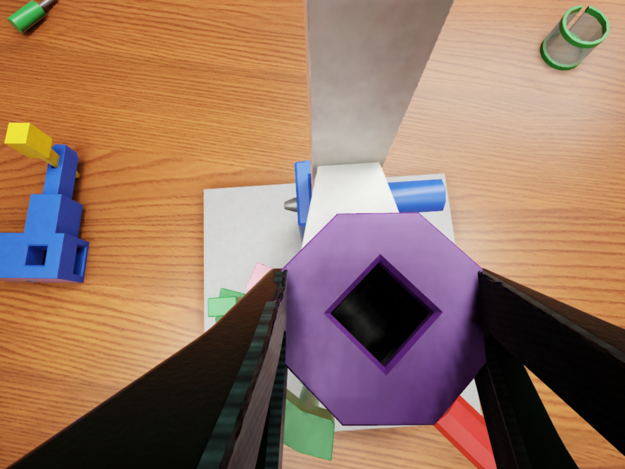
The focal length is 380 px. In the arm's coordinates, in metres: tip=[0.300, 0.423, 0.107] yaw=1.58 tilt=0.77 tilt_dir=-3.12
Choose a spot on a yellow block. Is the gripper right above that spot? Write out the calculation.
Yellow block: pixel (22, 134)
Where the gripper would land: (365, 295)
Offset right in the image ≈ -0.217 m
Offset up in the image ≈ 0.121 m
Image right, in the arm's axes = (cos(yaw), sin(yaw)) = (cos(1.58), sin(1.58)) = (-0.009, 1.000)
Image up, in the arm's axes = (-sin(yaw), cos(yaw)) = (-1.000, -0.009)
Move = offset right × image right + offset up × image up = -0.217 × (-0.009, 1.000) + 0.121 × (-1.000, -0.009) = (-0.119, -0.218) m
Target = tip + move = (0.300, 0.423) + (-0.119, -0.218) = (0.181, 0.205) m
Length of the move = √((-0.119)² + (-0.218)²) = 0.248 m
Lined up (within 0.02 m)? 0.248 ≥ 0.02, so no
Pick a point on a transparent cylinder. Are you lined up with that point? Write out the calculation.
Transparent cylinder: pixel (563, 49)
Where the gripper would land: (365, 295)
Offset right in the image ≈ 0.200 m
Offset up in the image ≈ 0.222 m
Image right, in the arm's axes = (cos(yaw), sin(yaw)) = (cos(1.58), sin(1.58)) = (-0.009, 1.000)
Image up, in the arm's axes = (-sin(yaw), cos(yaw)) = (-1.000, -0.009)
Move = offset right × image right + offset up × image up = 0.200 × (-0.009, 1.000) + 0.222 × (-1.000, -0.009) = (-0.224, 0.198) m
Target = tip + move = (0.300, 0.423) + (-0.224, 0.198) = (0.076, 0.621) m
Length of the move = √((-0.224)² + 0.198²) = 0.299 m
Lined up (within 0.02 m)? 0.299 ≥ 0.02, so no
